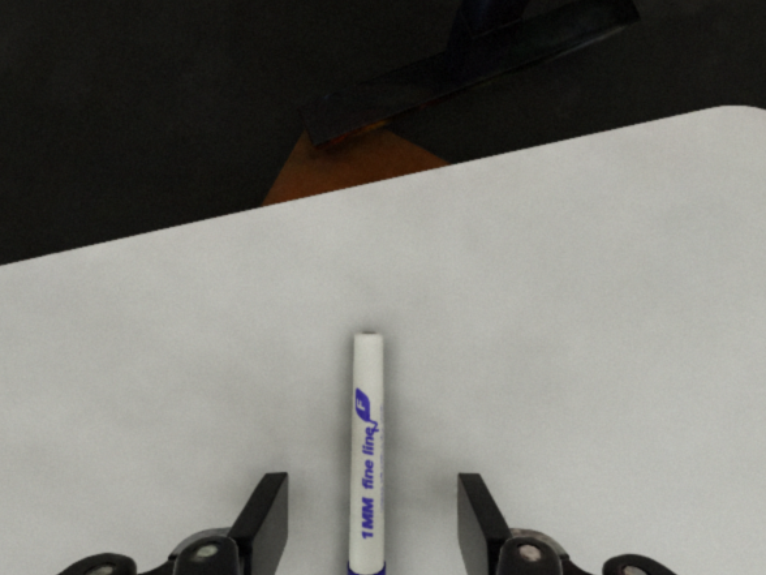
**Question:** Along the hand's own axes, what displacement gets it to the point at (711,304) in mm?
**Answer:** right: 122 millimetres / up: 62 millimetres / forward: 12 millimetres

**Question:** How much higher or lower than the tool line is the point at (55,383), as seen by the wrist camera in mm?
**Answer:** up: 35 millimetres

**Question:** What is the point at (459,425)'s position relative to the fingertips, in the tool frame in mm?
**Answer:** right: 30 millimetres / up: 20 millimetres / forward: 9 millimetres

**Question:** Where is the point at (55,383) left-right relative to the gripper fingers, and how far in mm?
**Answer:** left: 110 millimetres

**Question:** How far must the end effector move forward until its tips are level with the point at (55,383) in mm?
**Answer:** 6 millimetres

